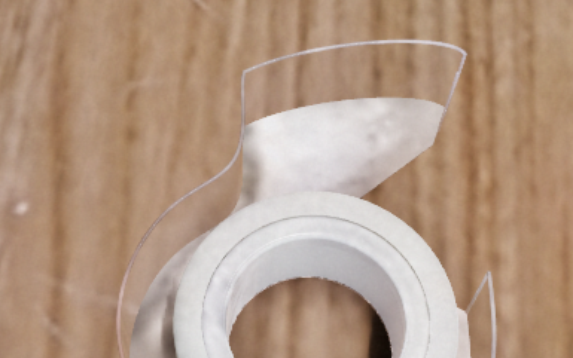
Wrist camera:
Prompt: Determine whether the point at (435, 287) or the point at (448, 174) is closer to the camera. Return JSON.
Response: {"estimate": "point at (435, 287)"}

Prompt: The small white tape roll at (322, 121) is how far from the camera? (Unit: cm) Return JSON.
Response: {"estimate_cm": 21.3}

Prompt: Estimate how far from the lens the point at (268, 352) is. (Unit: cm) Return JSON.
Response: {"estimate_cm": 19.5}

